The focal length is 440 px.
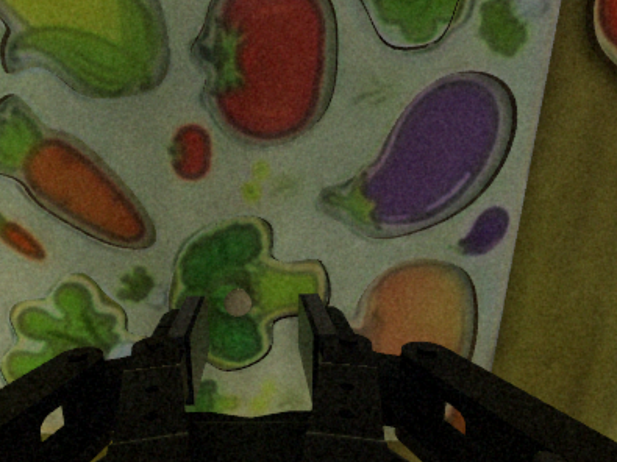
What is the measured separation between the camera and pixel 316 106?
0.17 meters

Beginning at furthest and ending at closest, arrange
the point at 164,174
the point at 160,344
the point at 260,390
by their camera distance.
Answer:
the point at 260,390 → the point at 164,174 → the point at 160,344

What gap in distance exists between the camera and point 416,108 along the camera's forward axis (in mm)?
180

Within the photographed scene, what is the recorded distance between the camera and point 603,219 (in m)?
0.20

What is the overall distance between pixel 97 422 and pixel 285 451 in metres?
0.06

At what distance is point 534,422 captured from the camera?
8.4cm

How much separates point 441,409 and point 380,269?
8.1 cm

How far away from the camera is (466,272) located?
19.1 cm

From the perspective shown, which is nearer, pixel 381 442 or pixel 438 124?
pixel 381 442

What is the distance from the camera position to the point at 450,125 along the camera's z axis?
0.18 meters

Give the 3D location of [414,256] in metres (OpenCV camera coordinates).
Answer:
(0.042, 0.012, 0.186)

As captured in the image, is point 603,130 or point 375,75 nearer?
point 375,75

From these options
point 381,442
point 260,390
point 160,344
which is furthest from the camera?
point 260,390

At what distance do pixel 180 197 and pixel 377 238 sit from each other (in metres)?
0.08

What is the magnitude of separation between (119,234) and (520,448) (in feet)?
0.49

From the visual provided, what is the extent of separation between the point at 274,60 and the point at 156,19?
4.5 cm

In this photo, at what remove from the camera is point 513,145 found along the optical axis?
18.4 cm

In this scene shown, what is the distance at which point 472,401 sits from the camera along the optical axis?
0.296 ft

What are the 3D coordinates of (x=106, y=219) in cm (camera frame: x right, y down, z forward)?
(-8.1, -0.4, 16.7)

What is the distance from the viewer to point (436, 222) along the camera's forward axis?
18.8 centimetres

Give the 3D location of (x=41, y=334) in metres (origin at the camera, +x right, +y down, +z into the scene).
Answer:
(-0.112, 0.044, 0.166)

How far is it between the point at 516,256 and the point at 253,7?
146 mm
